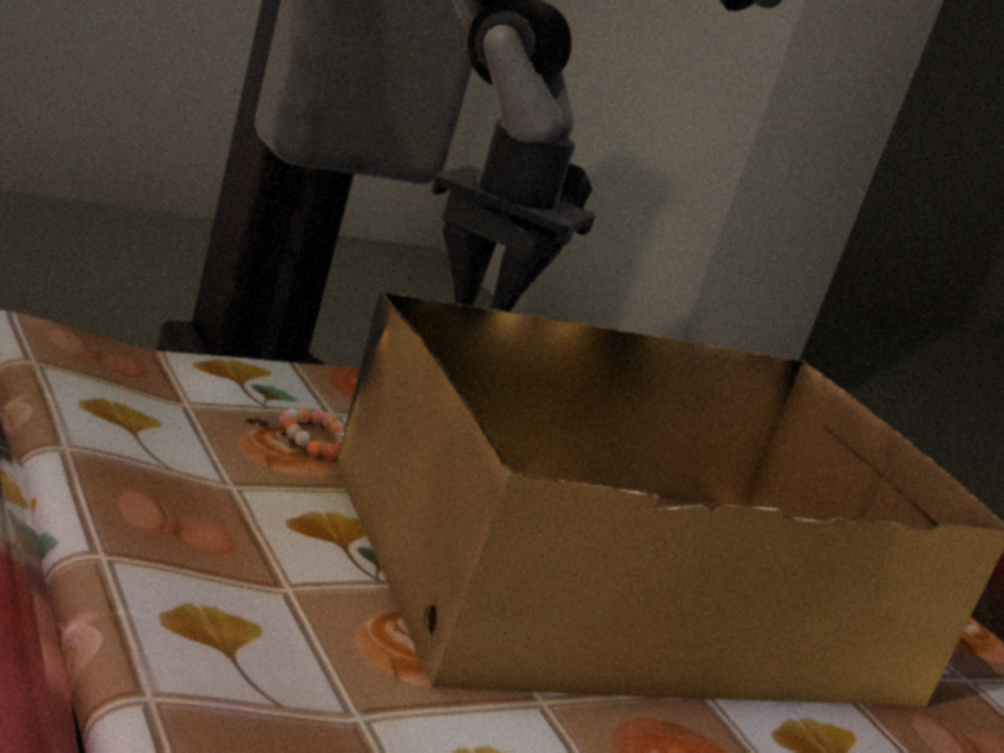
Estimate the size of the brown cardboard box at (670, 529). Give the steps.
Physical span ≈ 36.8 cm
Endpoints: (340, 478), (988, 579)
Apparent span = √((988 − 340)² + (579 − 478)²) = 656 px
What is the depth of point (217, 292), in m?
1.36
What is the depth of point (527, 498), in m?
0.60
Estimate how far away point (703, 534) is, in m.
0.64
